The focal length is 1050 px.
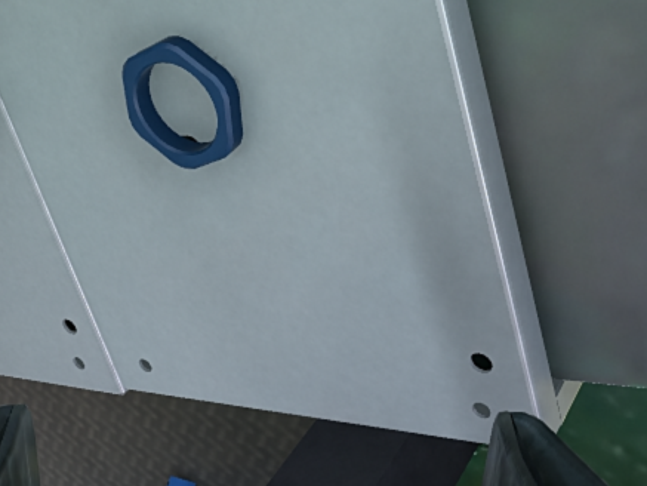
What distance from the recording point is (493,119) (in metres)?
0.188

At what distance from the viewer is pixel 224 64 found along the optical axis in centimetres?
19.9

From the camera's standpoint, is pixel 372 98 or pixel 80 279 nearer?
pixel 372 98

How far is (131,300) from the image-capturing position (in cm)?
25.4

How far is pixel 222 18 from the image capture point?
194 mm

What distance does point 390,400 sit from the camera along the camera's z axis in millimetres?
227

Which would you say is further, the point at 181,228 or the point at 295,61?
the point at 181,228

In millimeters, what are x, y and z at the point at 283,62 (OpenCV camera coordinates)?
(-7, -33, 192)

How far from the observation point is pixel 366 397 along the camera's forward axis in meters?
0.230

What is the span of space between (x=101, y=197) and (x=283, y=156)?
0.181 ft

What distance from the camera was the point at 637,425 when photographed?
4.013ft

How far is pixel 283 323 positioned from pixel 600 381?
0.220 ft

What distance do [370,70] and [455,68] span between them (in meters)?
0.016

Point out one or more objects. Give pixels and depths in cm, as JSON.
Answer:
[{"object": "lock nut", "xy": [187, 159], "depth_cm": 21.1}]

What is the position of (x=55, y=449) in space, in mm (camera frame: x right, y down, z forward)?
(-488, 375, 1933)

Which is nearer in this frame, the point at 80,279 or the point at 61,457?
the point at 80,279

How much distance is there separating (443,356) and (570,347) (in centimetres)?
2.5

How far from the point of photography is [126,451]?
1.811 m
